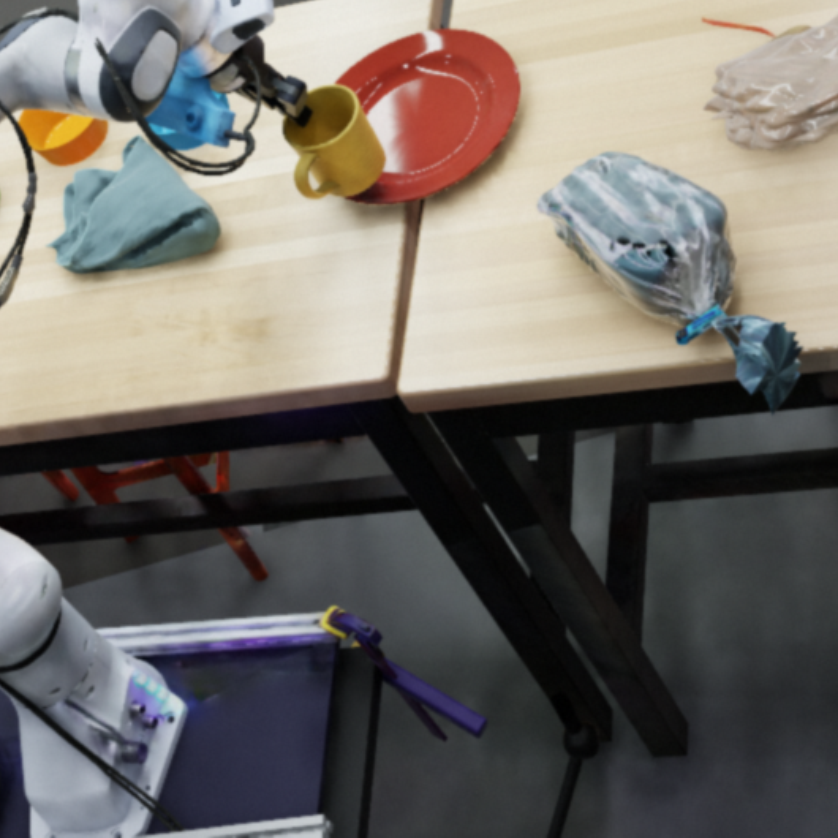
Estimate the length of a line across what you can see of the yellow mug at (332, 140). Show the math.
Physical size ≈ 12.2 cm
Edges: (320, 87), (346, 195)
Apparent size = √((346 - 320)² + (195 - 87)²) = 111 px
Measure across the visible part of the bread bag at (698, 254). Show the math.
Physical size ≈ 12.5 cm
Edges: (649, 314), (728, 219)
Apparent size = √((728 - 649)² + (314 - 219)²) = 124 px
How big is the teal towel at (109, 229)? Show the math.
Physical size ≈ 18.6 cm
Edges: (56, 262), (186, 184)
Apparent size = √((186 - 56)² + (262 - 184)²) = 152 px
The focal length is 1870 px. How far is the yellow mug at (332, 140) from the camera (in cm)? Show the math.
Distance = focal length · physical size / apparent size = 1870 · 12.2 / 111 = 205.5 cm
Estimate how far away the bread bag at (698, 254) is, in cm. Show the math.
Distance = focal length · physical size / apparent size = 1870 · 12.5 / 124 = 188.5 cm
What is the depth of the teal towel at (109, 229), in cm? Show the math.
Distance = focal length · physical size / apparent size = 1870 · 18.6 / 152 = 228.8 cm
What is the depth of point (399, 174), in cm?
210.9
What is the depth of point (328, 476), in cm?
311.5
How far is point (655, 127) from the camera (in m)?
2.010
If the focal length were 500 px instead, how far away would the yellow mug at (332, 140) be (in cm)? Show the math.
Distance = focal length · physical size / apparent size = 500 · 12.2 / 111 = 55.0 cm
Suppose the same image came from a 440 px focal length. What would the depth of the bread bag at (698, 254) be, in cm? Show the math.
Distance = focal length · physical size / apparent size = 440 · 12.5 / 124 = 44.4 cm
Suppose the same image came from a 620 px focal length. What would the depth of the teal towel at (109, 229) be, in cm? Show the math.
Distance = focal length · physical size / apparent size = 620 · 18.6 / 152 = 75.9 cm
